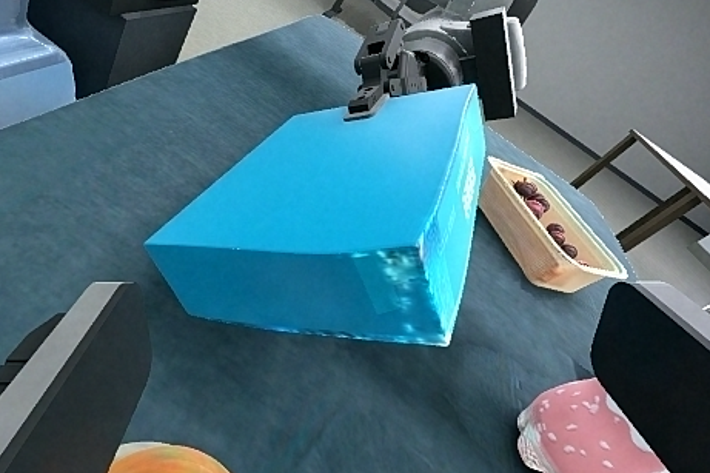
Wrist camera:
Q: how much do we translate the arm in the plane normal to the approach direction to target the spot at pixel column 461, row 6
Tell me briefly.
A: Go 139 millimetres right and 59 millimetres up.
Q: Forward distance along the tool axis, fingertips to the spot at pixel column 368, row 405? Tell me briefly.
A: I'd say 116 millimetres.
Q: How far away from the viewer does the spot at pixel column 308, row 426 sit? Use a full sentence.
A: The camera is 226 millimetres from the spot at pixel column 308, row 426.
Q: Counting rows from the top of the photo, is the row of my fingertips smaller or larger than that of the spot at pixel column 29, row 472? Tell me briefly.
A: The row number is smaller for the fingertips.
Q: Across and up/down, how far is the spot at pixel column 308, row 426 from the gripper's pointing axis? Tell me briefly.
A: Move 12 millimetres left and 151 millimetres down.
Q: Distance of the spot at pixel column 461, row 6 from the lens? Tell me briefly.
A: Roughly 420 millimetres from the viewpoint.
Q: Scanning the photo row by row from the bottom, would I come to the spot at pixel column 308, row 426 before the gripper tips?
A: Yes.
